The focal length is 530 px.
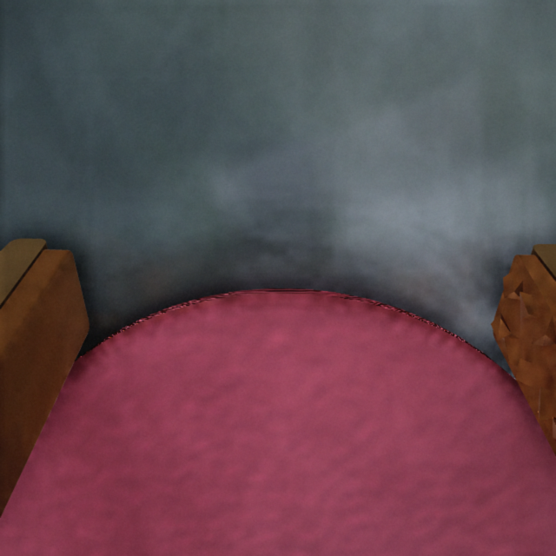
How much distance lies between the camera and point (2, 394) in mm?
47

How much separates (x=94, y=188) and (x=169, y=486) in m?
0.04

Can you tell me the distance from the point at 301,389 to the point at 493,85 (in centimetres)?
4.5

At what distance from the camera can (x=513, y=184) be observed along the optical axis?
2.74 inches

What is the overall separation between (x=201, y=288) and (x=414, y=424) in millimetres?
33

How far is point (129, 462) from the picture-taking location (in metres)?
0.07

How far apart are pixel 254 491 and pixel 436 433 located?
25mm

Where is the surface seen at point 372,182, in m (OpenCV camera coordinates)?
(0.012, -0.012, 0.070)

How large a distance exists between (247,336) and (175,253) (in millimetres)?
16

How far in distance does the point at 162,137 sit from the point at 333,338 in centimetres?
3.4

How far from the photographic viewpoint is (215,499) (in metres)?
0.07

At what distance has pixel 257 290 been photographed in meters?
0.07

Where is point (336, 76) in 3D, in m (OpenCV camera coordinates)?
(0.007, -0.025, 0.067)

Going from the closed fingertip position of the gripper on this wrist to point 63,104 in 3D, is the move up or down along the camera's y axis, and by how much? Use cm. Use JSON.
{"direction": "up", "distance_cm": 2.4}

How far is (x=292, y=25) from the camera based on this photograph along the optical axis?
0.07 m

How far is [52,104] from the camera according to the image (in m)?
0.07

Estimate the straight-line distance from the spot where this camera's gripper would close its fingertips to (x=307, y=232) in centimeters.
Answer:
0.9

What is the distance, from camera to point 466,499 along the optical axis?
0.232 ft

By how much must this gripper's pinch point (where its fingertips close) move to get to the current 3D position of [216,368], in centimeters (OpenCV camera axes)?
(-0.9, 1.0, 0.1)

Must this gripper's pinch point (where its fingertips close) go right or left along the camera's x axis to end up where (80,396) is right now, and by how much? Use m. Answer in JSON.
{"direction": "left", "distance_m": 0.026}

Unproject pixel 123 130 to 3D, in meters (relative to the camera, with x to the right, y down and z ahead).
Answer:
(-0.020, -0.019, 0.068)

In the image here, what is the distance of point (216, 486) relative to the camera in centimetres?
7.0
